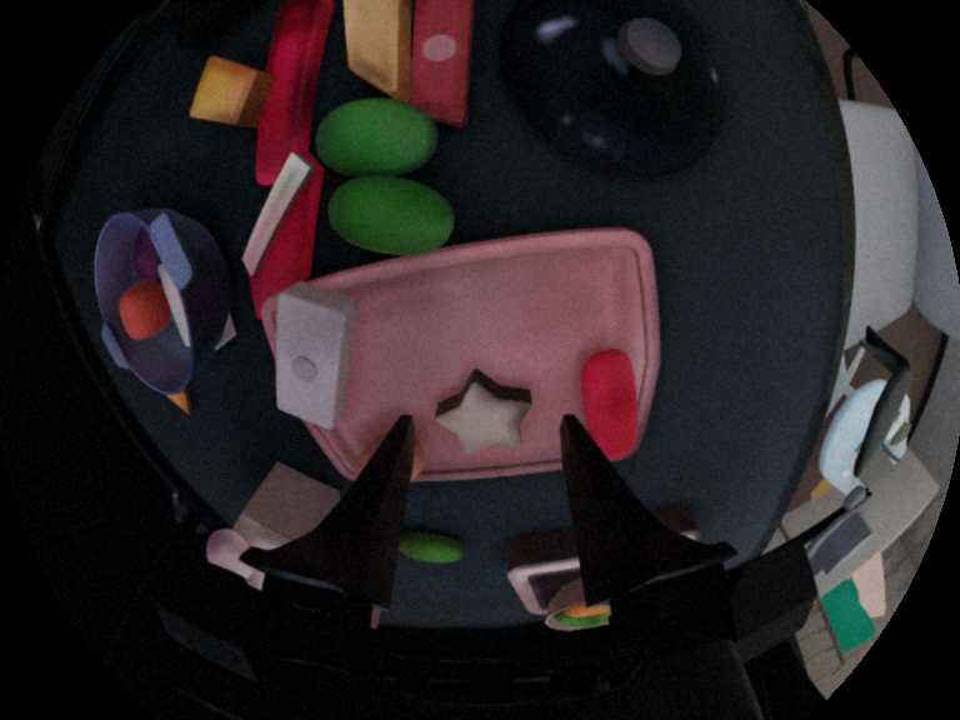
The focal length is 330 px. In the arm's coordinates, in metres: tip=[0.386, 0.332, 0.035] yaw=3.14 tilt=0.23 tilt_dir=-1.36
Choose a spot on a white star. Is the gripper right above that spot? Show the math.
White star: pixel (495, 425)
Spot straight below the gripper: (491, 355)
Error right in the image ≈ 0.003 m
Error up in the image ≈ -0.037 m
Image right, in the arm's axes = (cos(yaw), sin(yaw)) = (cos(3.14), sin(3.14)) = (-1.000, 0.002)
Image up, in the arm's axes = (-sin(yaw), cos(yaw)) = (-0.002, -1.000)
Move = error right · image right + error up · image up = 0.003 · (-1.000, 0.002) + (-0.037) · (-0.002, -1.000) = (-0.003, 0.037) m
New position = tip + move = (0.386, 0.332) + (-0.003, 0.037) = (0.383, 0.369) m
Length of the move = √((-0.003)² + 0.037²) = 0.037 m
Lined up (within 0.02 m)? 0.037 ≥ 0.02, so no
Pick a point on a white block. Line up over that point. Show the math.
White block: pixel (311, 329)
Spot straight below the gripper: (491, 355)
Error right in the image ≈ -0.088 m
Error up in the image ≈ 0.025 m
Image right, in the arm's axes = (cos(yaw), sin(yaw)) = (cos(3.14), sin(3.14)) = (-1.000, 0.002)
Image up, in the arm's axes = (-sin(yaw), cos(yaw)) = (-0.002, -1.000)
Move = error right · image right + error up · image up = -0.088 · (-1.000, 0.002) + 0.025 · (-0.002, -1.000) = (0.088, -0.025) m
New position = tip + move = (0.386, 0.332) + (0.088, -0.025) = (0.474, 0.307) m
Length of the move = √(0.088² + (-0.025)²) = 0.091 m
Lined up before moving (within 0.02 m)? 0.091 ≥ 0.02, so no
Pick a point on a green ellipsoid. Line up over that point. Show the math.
Green ellipsoid: pixel (415, 223)
Spot straight below the gripper: (491, 355)
Error right in the image ≈ -0.031 m
Error up in the image ≈ 0.072 m
Image right, in the arm's axes = (cos(yaw), sin(yaw)) = (cos(3.14), sin(3.14)) = (-1.000, 0.002)
Image up, in the arm's axes = (-sin(yaw), cos(yaw)) = (-0.002, -1.000)
Move = error right · image right + error up · image up = -0.031 · (-1.000, 0.002) + 0.072 · (-0.002, -1.000) = (0.031, -0.072) m
New position = tip + move = (0.386, 0.332) + (0.031, -0.072) = (0.417, 0.260) m
Length of the move = √(0.031² + (-0.072)²) = 0.078 m
Lined up before moving (within 0.02 m)? 0.078 ≥ 0.02, so no
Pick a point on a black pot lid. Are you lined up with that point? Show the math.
Black pot lid: pixel (638, 56)
Spot straight below the gripper: (491, 355)
Error right in the image ≈ 0.057 m
Error up in the image ≈ 0.147 m
Image right, in the arm's axes = (cos(yaw), sin(yaw)) = (cos(3.14), sin(3.14)) = (-1.000, 0.002)
Image up, in the arm's axes = (-sin(yaw), cos(yaw)) = (-0.002, -1.000)
Move = error right · image right + error up · image up = 0.057 · (-1.000, 0.002) + 0.147 · (-0.002, -1.000) = (-0.057, -0.147) m
New position = tip + move = (0.386, 0.332) + (-0.057, -0.147) = (0.329, 0.185) m
Length of the move = √((-0.057)² + (-0.147)²) = 0.158 m
Lined up (within 0.02 m)? 0.158 ≥ 0.02, so no
